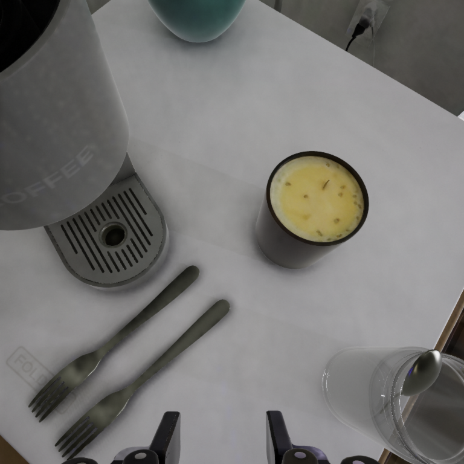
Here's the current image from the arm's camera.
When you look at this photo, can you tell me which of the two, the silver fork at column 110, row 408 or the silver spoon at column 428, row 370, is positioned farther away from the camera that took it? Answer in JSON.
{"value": "silver fork"}
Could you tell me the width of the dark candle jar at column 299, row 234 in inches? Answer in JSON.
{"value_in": 4.6}
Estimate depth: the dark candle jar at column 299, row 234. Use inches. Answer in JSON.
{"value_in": 10.9}
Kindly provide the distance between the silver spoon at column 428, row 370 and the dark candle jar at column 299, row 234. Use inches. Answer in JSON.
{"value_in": 5.1}
